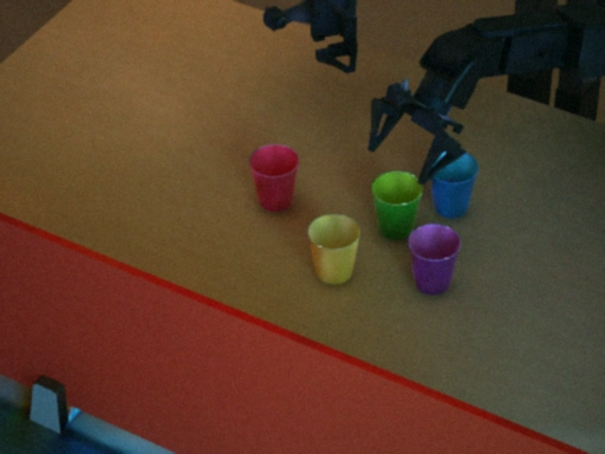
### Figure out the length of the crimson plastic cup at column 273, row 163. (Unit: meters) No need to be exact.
About 0.1 m

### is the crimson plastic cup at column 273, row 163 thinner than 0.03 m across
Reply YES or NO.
NO

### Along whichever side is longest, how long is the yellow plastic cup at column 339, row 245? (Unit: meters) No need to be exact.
About 0.1 m

